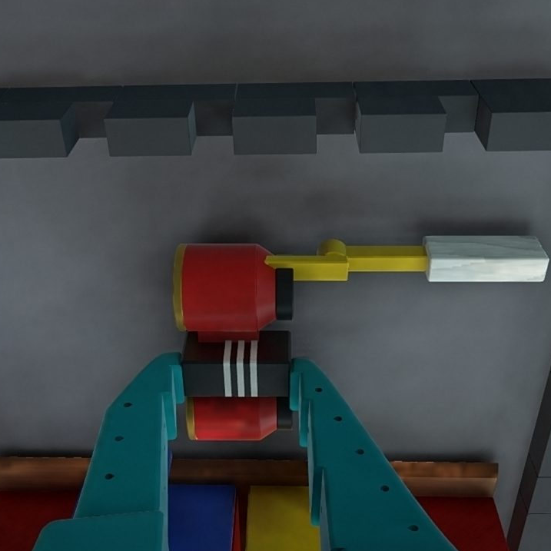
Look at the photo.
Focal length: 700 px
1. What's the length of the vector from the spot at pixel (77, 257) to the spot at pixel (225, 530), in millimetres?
86 millimetres
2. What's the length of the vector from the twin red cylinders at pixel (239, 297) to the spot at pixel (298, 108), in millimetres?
42 millimetres
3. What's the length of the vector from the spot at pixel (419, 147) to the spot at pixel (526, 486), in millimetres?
124 millimetres
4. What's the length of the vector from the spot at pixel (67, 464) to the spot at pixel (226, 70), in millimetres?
127 millimetres
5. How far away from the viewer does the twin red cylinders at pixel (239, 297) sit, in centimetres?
15.0 centimetres
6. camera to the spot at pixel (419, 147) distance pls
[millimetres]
133 millimetres
